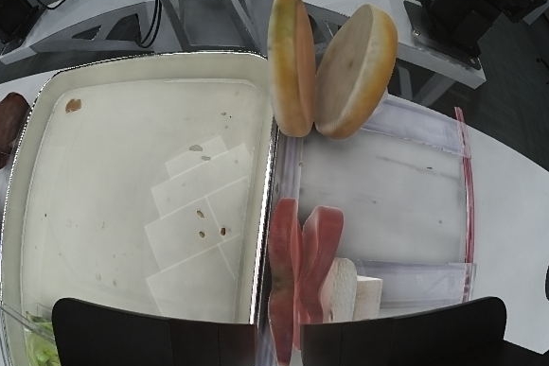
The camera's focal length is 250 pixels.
Left of the end effector or right of it, where's the point at 63,251?
left
Determine if the end effector, advanced 2.1 cm along its pointing direction, would still be short of the red tomato slice at 284,227. Yes or no?
no
teleop check: sideways distance from claw to the point at 435,268 (centimeters)?
12.5 cm right
which direction should the robot hand go, and how much, to face the red tomato slice at 284,227 straight on
Use centimeters.
0.3 cm right, 4.6 cm up
How far away along the pointing direction is the point at 435,268 from the gripper fingertips (centimeters)?
6.6 cm
